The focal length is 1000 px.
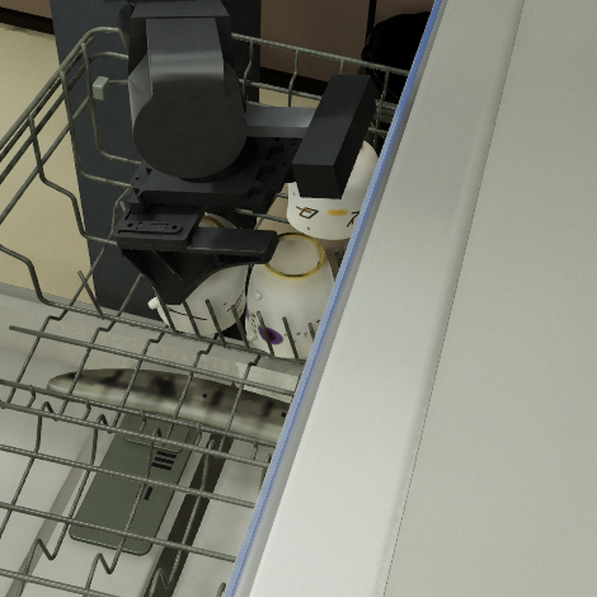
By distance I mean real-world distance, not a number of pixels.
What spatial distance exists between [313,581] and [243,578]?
0.70 inches

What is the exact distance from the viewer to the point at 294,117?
604 mm

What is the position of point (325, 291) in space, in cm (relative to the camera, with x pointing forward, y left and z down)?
(69.8, -2.0, -0.5)

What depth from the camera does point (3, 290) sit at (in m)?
1.18

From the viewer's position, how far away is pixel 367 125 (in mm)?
622

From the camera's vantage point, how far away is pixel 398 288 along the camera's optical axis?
1.079 ft

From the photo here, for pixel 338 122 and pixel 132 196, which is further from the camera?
pixel 132 196

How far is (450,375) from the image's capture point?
30.9 cm

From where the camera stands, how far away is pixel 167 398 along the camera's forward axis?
2.393 feet

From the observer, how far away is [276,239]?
621 mm

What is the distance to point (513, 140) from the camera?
386mm

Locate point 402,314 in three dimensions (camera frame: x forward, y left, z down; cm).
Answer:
(32.2, -3.3, 0.5)

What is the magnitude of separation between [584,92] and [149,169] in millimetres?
322

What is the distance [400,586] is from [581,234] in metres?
0.15

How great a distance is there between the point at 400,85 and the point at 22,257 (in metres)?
0.97

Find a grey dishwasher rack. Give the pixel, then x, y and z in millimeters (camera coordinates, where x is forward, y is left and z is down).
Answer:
(156, 400), at (728, 98, 71)
